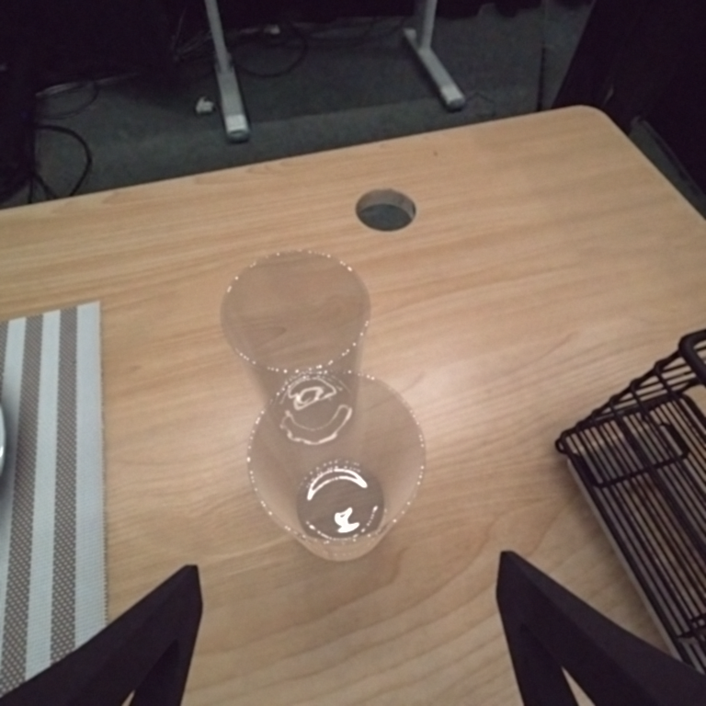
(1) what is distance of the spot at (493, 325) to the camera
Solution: 309 mm
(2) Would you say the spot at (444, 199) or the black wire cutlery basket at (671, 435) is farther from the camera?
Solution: the spot at (444, 199)
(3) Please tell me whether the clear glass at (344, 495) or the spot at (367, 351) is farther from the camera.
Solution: the spot at (367, 351)
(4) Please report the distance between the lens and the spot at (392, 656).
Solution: 214 mm
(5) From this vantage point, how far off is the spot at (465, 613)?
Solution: 224 mm
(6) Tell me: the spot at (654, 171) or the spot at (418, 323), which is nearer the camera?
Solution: the spot at (418, 323)
